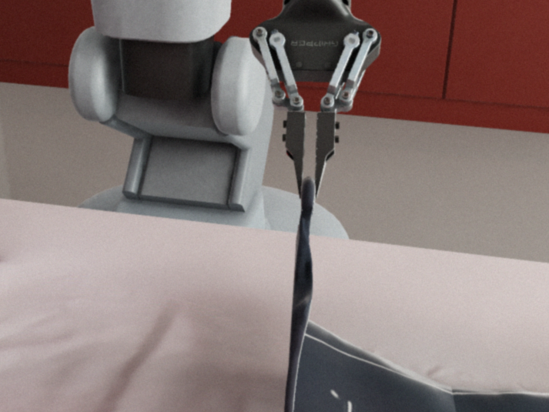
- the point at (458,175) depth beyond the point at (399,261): 56 inches
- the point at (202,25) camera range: 47 inches
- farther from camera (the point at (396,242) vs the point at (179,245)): the point at (396,242)
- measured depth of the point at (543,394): 32 inches
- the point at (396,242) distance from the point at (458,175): 17 inches
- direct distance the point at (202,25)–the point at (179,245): 13 inches
